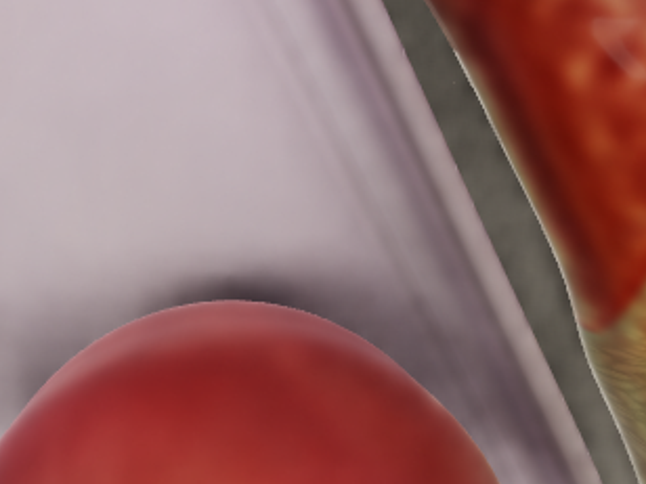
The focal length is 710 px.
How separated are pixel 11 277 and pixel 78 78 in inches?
1.45

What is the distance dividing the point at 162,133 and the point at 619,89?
6.6cm

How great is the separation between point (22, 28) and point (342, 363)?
7.2 centimetres

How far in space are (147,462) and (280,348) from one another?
0.021m

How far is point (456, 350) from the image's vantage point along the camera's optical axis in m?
0.131

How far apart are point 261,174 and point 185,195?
0.013 metres

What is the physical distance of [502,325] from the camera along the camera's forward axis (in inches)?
4.69

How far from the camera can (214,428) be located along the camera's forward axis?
71 mm

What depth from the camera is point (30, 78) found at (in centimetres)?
10.9

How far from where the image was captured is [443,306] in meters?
0.126

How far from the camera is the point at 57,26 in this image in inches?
4.23

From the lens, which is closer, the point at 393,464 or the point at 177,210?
the point at 393,464

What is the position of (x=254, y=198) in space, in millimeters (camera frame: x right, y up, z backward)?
(-12, 7, -120)

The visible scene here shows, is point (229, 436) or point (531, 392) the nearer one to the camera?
point (229, 436)

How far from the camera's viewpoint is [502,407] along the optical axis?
0.434ft

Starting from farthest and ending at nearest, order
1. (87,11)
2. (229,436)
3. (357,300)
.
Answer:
1. (357,300)
2. (87,11)
3. (229,436)

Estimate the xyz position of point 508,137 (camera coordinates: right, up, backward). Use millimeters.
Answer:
(26, 15, -107)

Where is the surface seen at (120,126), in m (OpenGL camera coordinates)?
(-0.033, 0.019, -0.113)

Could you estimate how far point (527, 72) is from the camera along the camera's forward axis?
0.098 meters

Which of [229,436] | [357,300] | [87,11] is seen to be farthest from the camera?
[357,300]

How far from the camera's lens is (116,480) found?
6.8 cm
